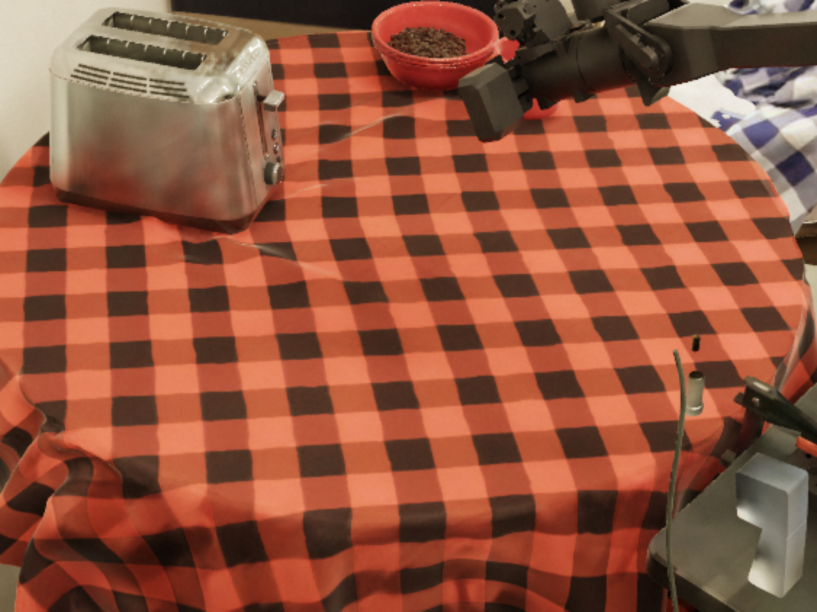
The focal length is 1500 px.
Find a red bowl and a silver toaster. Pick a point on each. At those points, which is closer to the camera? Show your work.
Red bowl: at (428, 74), depth ≈ 188.7 cm
Silver toaster: at (189, 148), depth ≈ 158.0 cm
Depths: 158.0 < 188.7
Closer: silver toaster
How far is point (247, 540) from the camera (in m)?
1.326
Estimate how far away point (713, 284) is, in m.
1.628
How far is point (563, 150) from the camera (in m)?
1.836
